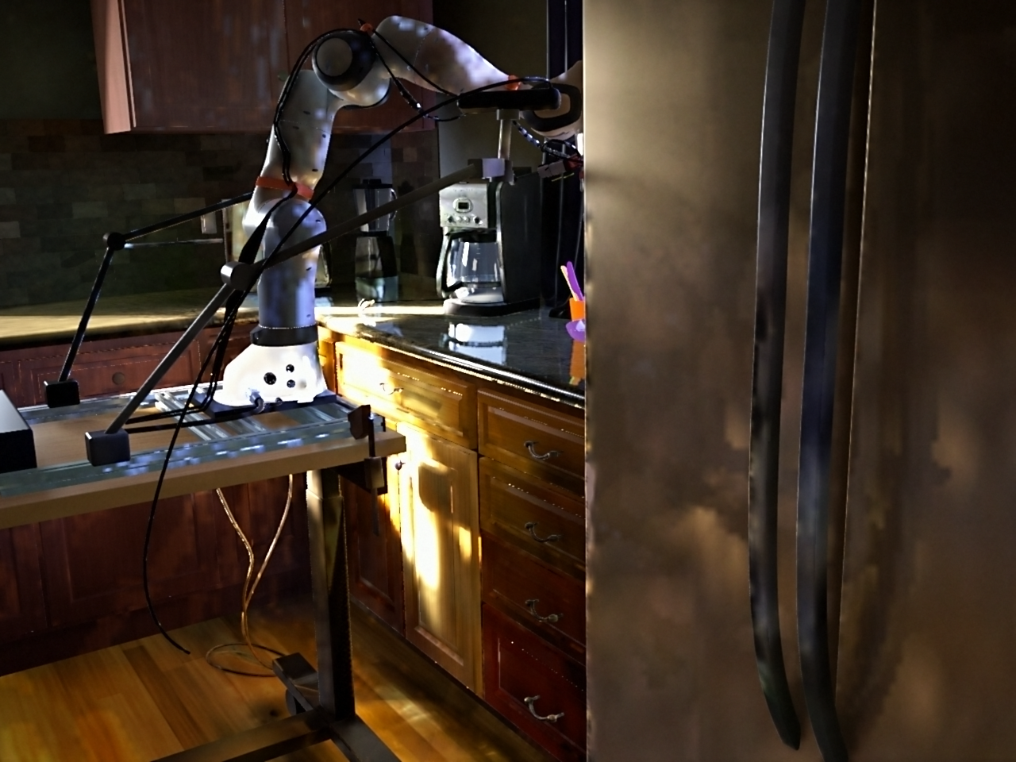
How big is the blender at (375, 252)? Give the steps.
Real span ≈ 13.9 cm
Endpoints: (375, 237), (376, 278)
Apparent span = √((376 − 375)² + (278 − 237)²) = 41 px
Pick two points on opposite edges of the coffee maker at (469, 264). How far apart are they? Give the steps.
Real span ≈ 17.3 cm
Endpoints: (469, 233), (469, 301)
Apparent span = 301 − 233 = 68 px
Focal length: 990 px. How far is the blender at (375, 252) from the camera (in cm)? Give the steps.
Depth = focal length × real span ÷ apparent span = 990 × 13.9 ÷ 41 = 335.6 cm
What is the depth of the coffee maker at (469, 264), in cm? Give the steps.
Depth = focal length × real span ÷ apparent span = 990 × 17.3 ÷ 68 = 251.9 cm
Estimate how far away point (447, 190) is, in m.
2.519
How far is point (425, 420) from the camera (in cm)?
223.1
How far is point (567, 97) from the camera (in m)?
1.767
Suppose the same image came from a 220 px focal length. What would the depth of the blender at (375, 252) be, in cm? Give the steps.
Depth = focal length × real span ÷ apparent span = 220 × 13.9 ÷ 41 = 74.6 cm
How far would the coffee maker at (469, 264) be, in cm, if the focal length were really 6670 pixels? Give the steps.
Depth = focal length × real span ÷ apparent span = 6670 × 17.3 ÷ 68 = 1696.9 cm
